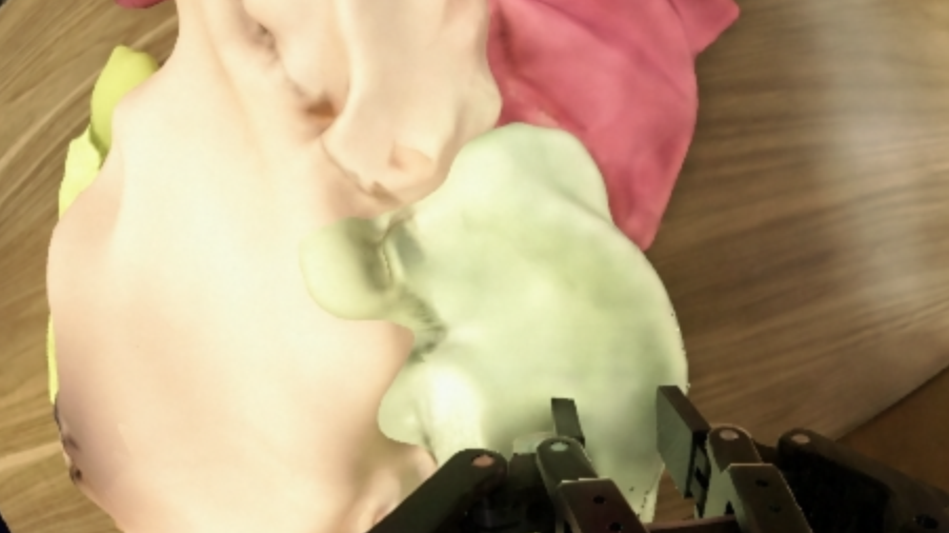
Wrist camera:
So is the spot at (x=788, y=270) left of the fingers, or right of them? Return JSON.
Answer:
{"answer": "right"}
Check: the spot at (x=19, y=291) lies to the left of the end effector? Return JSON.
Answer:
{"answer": true}
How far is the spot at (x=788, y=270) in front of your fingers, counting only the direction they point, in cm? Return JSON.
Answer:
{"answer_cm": 4.0}
